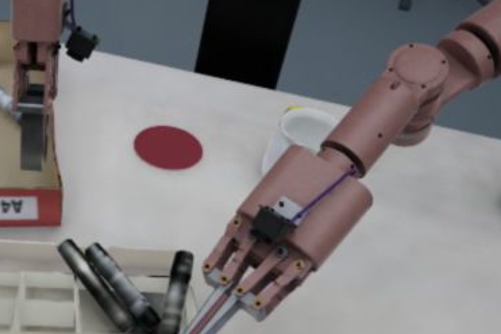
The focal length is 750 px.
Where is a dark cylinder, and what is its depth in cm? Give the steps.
Position in the image: (100, 263)
Opposite edges: (89, 246), (155, 326)
Size in the image = √((155 − 89)² + (326 − 246)²) = 104 px
True size ≈ 9.6 cm
Distance from the camera = focal length × true size ÷ size in the image = 750 × 9.6 ÷ 104 = 69.2 cm
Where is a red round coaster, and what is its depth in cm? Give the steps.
Position in the image: (170, 145)
Opposite edges: (133, 148), (202, 148)
Size in the image = 202 − 133 = 69 px
True size ≈ 9.1 cm
Distance from the camera = focal length × true size ÷ size in the image = 750 × 9.1 ÷ 69 = 98.9 cm
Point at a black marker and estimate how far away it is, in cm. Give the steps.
Position in the image: (111, 304)
Opposite edges: (62, 242), (128, 329)
Size in the image = √((128 − 62)² + (329 − 242)²) = 109 px
True size ≈ 10.2 cm
Distance from the camera = focal length × true size ÷ size in the image = 750 × 10.2 ÷ 109 = 70.2 cm
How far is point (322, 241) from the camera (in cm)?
61.9
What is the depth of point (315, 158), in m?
0.65
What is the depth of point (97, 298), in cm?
69.2
